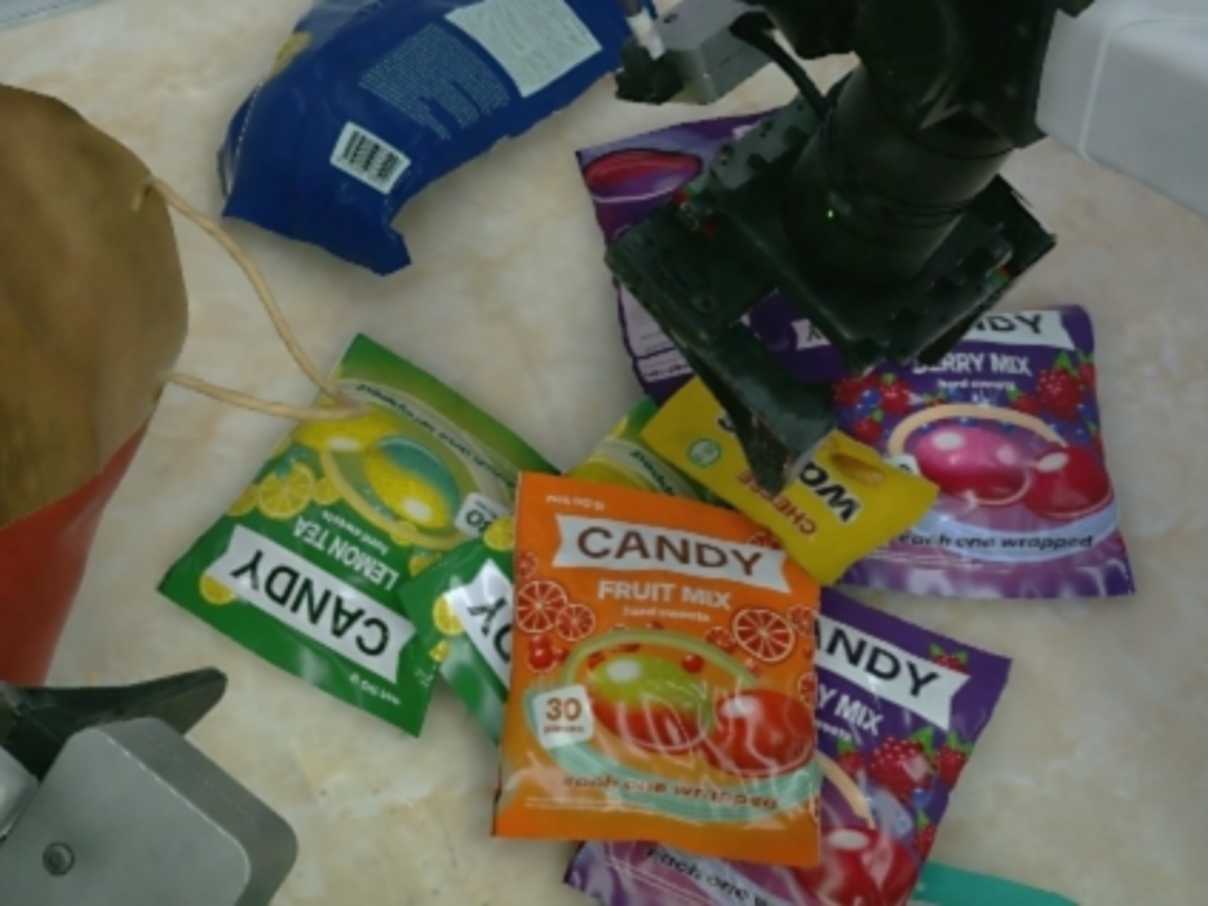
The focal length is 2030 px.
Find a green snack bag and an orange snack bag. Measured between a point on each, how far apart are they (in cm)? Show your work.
Green snack bag: at (465, 596), depth: about 83.8 cm
Orange snack bag: at (636, 602), depth: about 81.6 cm
Offset across the image: about 6.8 cm
Depth offset = 83.8 - 81.6 = 2.2 cm
Total distance = sqrt(offset across the image^2 + depth offset^2) = sqrt(6.8^2 + 2.2^2) = 7.1 cm
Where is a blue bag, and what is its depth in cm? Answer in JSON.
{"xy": [391, 55], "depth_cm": 93.2}
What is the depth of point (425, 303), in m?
0.949
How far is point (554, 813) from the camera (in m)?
0.797
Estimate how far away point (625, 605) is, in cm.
81.6
